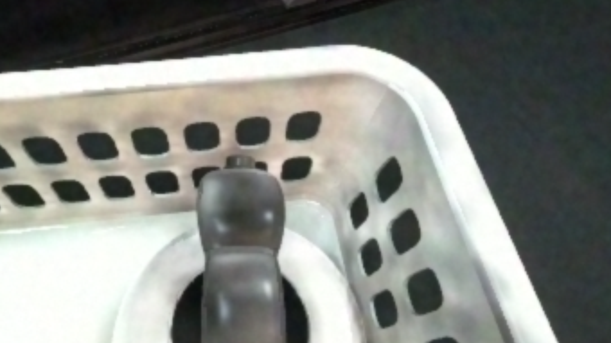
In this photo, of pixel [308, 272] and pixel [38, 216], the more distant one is pixel [38, 216].
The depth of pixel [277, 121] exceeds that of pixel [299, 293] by 2.8 cm.
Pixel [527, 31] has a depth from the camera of 37.3 cm.
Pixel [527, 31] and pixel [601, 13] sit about 7.3 cm from each other.
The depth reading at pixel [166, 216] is 23.7 cm.
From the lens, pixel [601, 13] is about 39.6 cm away.
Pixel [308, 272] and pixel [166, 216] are 10.7 cm apart.
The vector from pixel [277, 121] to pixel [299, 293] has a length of 7.8 cm.
